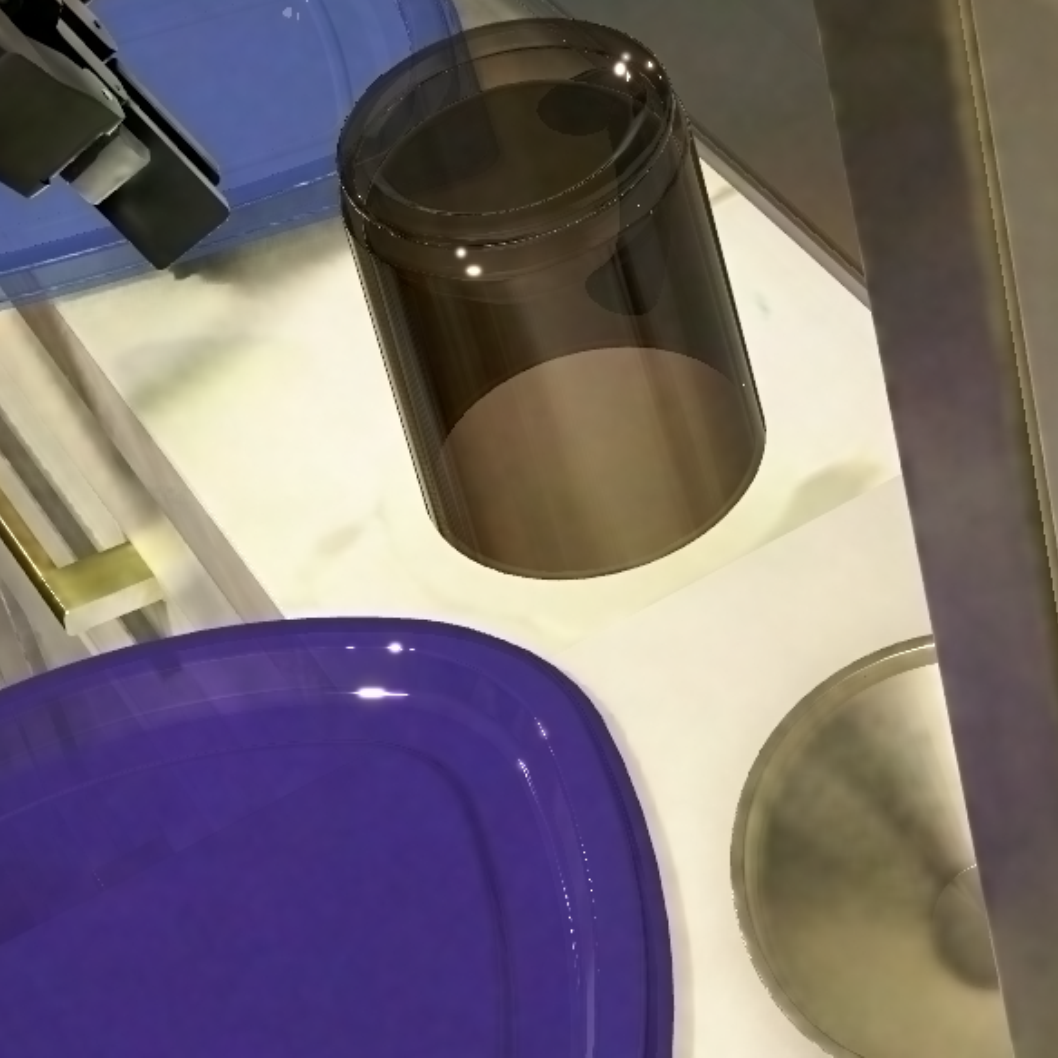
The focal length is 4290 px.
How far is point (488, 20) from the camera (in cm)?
100.2
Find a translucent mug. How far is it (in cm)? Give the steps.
Position in the image: (549, 158)
Opposite edges: (475, 27), (630, 570)
Size in pixels = sqrt((630 - 475)**2 + (570 - 27)**2) = 565 px
Physical size ~ 11.1 cm
Distance = focal length * physical size / size in pixels = 4290 * 11.1 / 565 = 84.3 cm
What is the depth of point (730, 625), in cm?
83.4
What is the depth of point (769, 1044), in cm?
75.4
